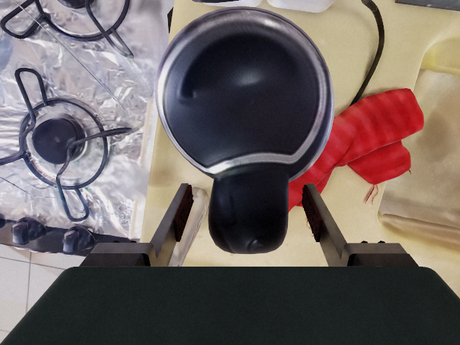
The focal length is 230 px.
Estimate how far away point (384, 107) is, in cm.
30.5
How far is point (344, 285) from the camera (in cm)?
8.4
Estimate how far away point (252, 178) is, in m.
0.126
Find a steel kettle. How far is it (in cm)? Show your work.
Location: (236, 89)
Opposite edges: (208, 12), (288, 195)
Size in the image = sqrt((288 - 208)^2 + (195 - 12)^2) = 200 px
Actual size ≈ 10.3 cm
Distance from the camera = focal length * actual size / size in the image = 230 * 10.3 / 200 = 11.8 cm
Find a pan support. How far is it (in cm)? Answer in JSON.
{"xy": [29, 129], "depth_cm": 33.6}
